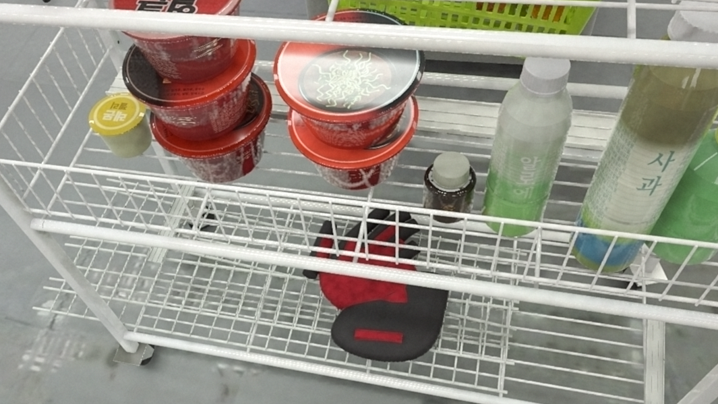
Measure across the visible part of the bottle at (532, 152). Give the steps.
Real size ~ 5.2 cm
Edge pixels: (492, 145), (560, 157)
Apparent size = sqrt((560 - 492)**2 + (157 - 145)**2) = 69 px
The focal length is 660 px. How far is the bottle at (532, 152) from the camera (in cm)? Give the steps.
Depth = focal length * real size / apparent size = 660 * 5.2 / 69 = 49.7 cm
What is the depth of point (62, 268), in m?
0.743
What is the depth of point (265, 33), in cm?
37.9
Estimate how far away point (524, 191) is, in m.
0.533
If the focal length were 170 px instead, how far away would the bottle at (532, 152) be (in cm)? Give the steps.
Depth = focal length * real size / apparent size = 170 * 5.2 / 69 = 12.8 cm
